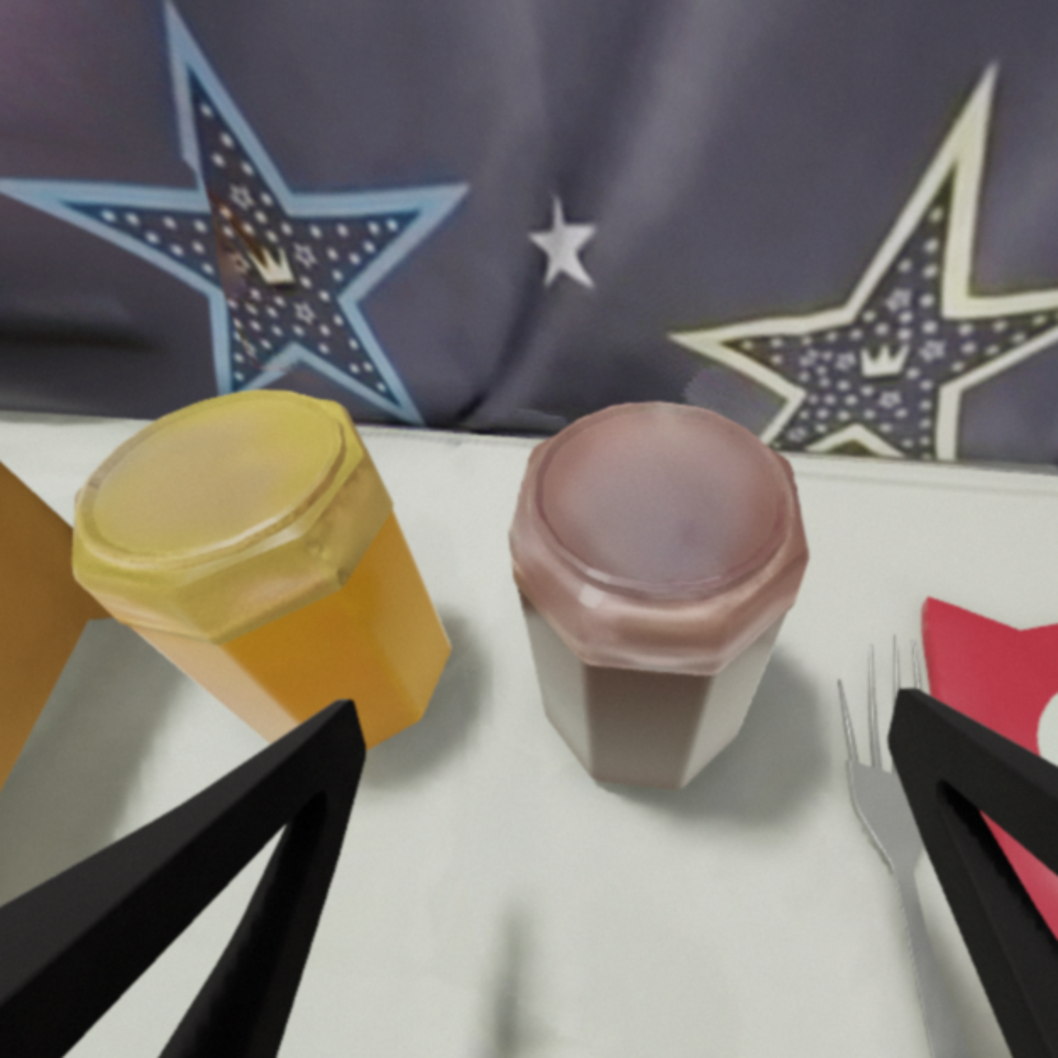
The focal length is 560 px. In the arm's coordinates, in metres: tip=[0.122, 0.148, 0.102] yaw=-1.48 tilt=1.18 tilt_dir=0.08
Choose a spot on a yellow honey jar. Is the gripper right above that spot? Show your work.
Yellow honey jar: pixel (356, 627)
Spot straight below the gripper: (618, 843)
Gap right in the picture ≈ -0.070 m
Gap up in the picture ≈ 0.036 m
Picture right, in the arm's axes = (cos(yaw), sin(yaw)) = (cos(-1.48), sin(-1.48)) = (0.091, -0.996)
Picture up, in the arm's axes = (-sin(yaw), cos(yaw)) = (0.996, 0.091)
Move = gap right · picture right + gap up · picture up = -0.070 · (0.091, -0.996) + 0.036 · (0.996, 0.091) = (0.029, 0.073) m
Target = tip + move = (0.122, 0.148) + (0.029, 0.073) = (0.151, 0.221) m
Length of the move = √(0.029² + 0.073²) = 0.079 m
Lined up (within 0.02 m)? 0.079 ≥ 0.02, so no
